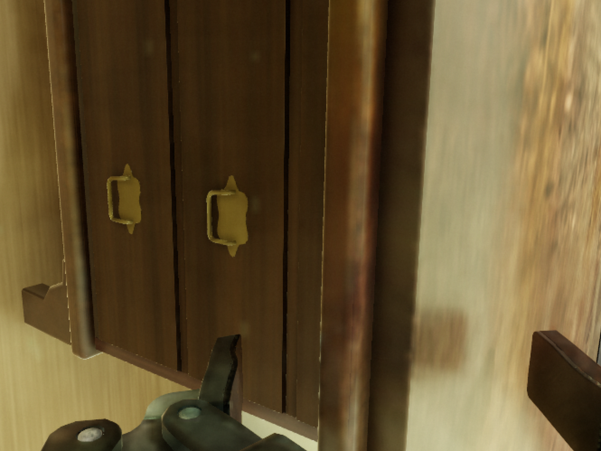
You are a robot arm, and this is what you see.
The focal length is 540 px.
Question: closer to camera: the drawer at (113, 98) or the surface at (342, 374)?
Answer: the surface at (342, 374)

Question: Tell me how far into the scene the surface at (231, 292) sits, measured from the camera. Answer in centimeters.
Answer: 60.4 cm

Question: Distance between the surface at (42, 185) and the drawer at (113, 98) please
Answer in centimeters.
Answer: 28.7 cm

Question: How far does the surface at (10, 223) lie from the point of view of this shot? Answer in centimeters.
Answer: 83.3 cm

Question: What's the distance to the surface at (28, 310) from the camera position? Answer in centimeters.
Answer: 86.0 cm

Question: What is the distance between the camera and the surface at (123, 418)? Answer in centimeters.
Answer: 107.3 cm

Question: The surface at (357, 327) and the surface at (42, 185): which one is nearer to the camera?
Answer: the surface at (357, 327)

